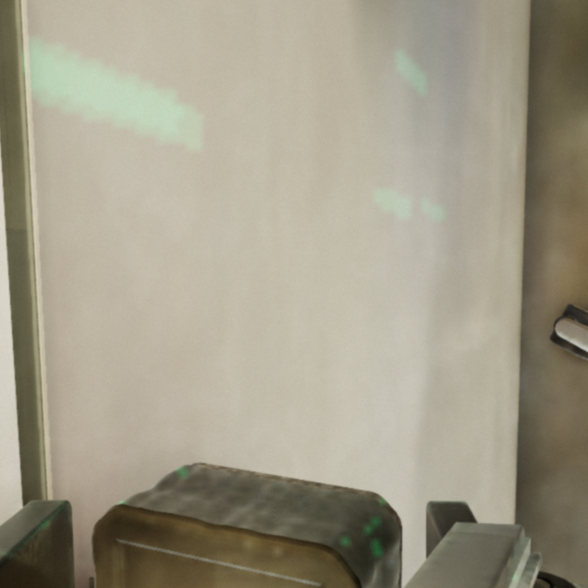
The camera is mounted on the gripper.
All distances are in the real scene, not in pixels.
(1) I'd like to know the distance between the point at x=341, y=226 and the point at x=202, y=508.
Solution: 21.4 cm
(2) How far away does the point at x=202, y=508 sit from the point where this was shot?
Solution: 14.4 cm
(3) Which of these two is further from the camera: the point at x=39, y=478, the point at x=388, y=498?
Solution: the point at x=388, y=498
